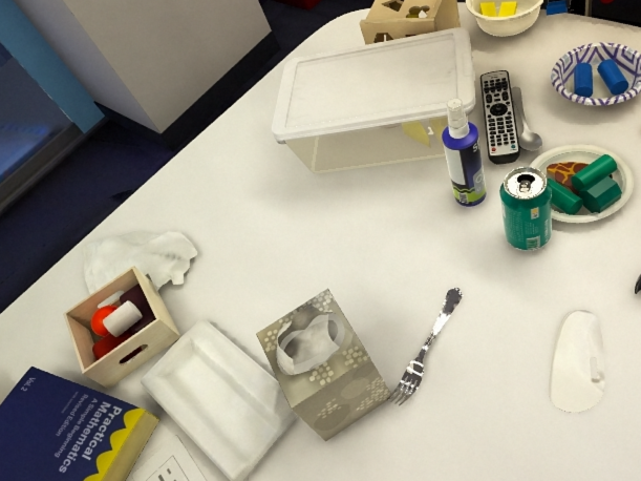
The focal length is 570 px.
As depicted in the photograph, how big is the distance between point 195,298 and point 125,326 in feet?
0.376

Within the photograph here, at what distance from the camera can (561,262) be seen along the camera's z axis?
2.525 feet

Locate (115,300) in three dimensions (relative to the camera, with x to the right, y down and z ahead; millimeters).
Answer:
(-336, 99, 966)

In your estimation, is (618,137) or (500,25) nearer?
(618,137)

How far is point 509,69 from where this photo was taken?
40.10 inches

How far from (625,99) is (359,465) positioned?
675 millimetres

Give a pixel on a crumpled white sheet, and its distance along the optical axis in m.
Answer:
(102, 265), 1.031 m

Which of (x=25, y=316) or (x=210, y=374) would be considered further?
(x=25, y=316)

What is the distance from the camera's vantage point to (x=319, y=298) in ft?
2.330

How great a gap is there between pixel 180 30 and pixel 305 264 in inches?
65.75

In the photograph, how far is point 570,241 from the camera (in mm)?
783

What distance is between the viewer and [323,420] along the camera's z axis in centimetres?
69.3

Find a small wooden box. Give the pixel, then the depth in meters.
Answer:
(151,340), 0.880 meters

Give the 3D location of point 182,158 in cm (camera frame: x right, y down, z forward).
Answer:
(-27.9, -16.8, 117.0)

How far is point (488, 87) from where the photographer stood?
0.976m

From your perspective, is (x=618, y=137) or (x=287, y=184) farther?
(x=287, y=184)

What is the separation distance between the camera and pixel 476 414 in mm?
693

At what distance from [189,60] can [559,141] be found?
1797 millimetres

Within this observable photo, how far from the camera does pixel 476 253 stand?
0.821m
